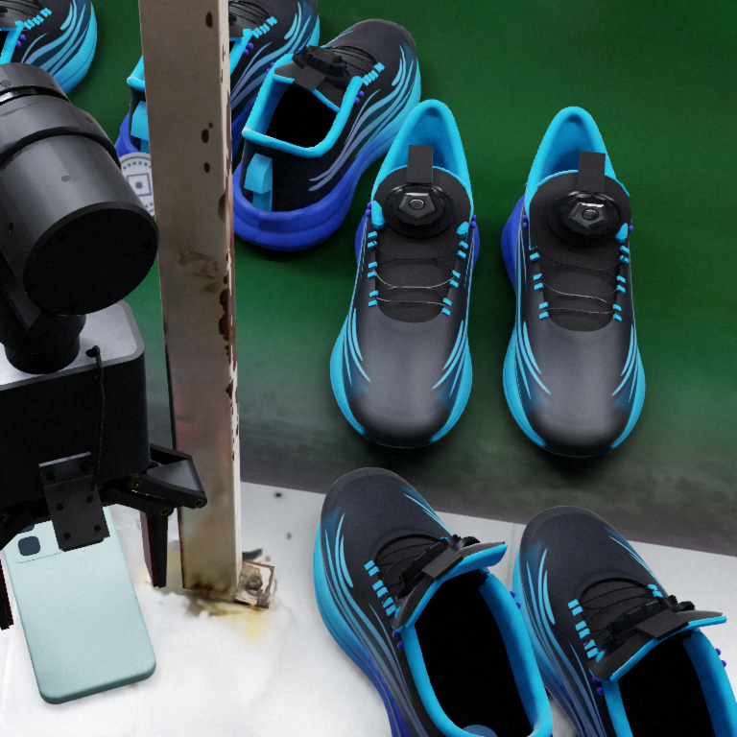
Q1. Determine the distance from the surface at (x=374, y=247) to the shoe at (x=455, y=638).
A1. 11.7 inches

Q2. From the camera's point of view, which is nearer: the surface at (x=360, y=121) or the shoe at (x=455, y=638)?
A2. The shoe at (x=455, y=638)

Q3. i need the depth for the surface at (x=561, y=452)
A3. 46.0 inches

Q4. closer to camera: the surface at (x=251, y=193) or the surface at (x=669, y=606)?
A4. The surface at (x=669, y=606)

